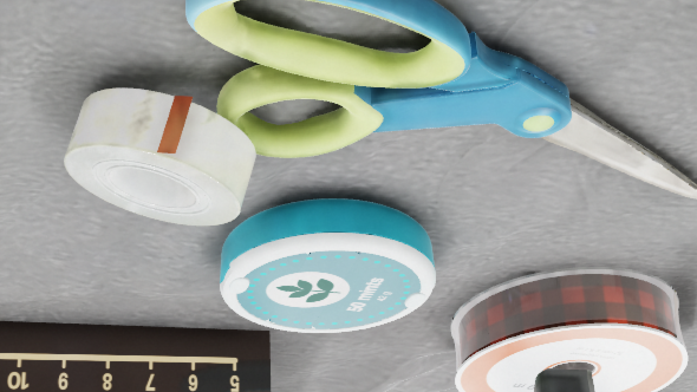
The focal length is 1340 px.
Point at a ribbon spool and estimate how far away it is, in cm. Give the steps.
Location: (620, 347)
Endpoints: (454, 348), (680, 331)
Apparent span = √((680 - 454)² + (348 - 331)²) = 227 px
Real span ≈ 9.3 cm
Distance from the camera = focal length × real span / apparent span = 1340 × 9.3 / 227 = 54.9 cm
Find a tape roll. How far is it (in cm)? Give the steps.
Location: (145, 138)
Endpoints: (74, 129), (249, 180)
Apparent span = √((249 - 74)² + (180 - 129)²) = 182 px
Real span ≈ 5.2 cm
Distance from the camera = focal length × real span / apparent span = 1340 × 5.2 / 182 = 38.3 cm
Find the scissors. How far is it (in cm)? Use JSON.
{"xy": [301, 64], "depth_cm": 37.4}
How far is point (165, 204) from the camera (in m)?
0.41
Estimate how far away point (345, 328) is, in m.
0.52
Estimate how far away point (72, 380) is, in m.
0.53
